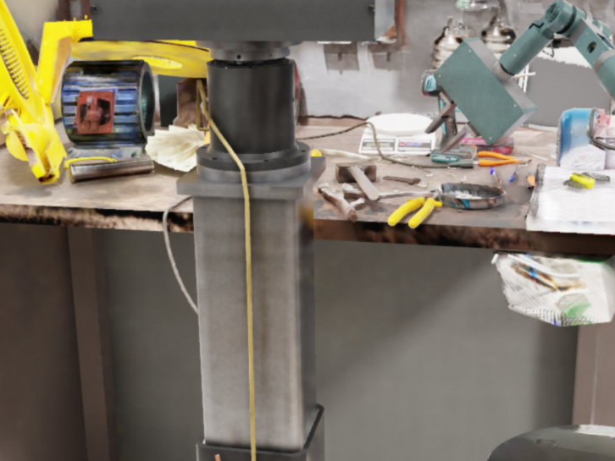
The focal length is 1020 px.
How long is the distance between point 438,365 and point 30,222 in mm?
1084

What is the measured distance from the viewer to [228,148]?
3.733 feet

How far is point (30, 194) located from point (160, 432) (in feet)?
3.376

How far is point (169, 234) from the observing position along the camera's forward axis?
2427mm

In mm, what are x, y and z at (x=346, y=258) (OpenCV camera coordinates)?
(89, 65, 2356)

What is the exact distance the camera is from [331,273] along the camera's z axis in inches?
93.47

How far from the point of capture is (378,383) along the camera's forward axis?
95.86 inches

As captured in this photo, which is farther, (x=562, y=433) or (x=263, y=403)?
(x=562, y=433)

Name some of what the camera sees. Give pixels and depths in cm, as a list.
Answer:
- steel pipe [133,168]: 185.2 cm

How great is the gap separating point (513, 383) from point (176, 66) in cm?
105.4

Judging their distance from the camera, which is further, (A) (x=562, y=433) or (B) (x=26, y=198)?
(B) (x=26, y=198)

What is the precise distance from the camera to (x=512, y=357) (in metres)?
2.347

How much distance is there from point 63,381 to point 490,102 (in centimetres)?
136.2

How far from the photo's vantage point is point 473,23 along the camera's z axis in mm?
2140

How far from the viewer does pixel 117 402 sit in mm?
2598

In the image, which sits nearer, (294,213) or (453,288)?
(294,213)

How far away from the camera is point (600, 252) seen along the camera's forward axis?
1.516 m

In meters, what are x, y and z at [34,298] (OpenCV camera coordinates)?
(-0.614, 0.152, 2.280)
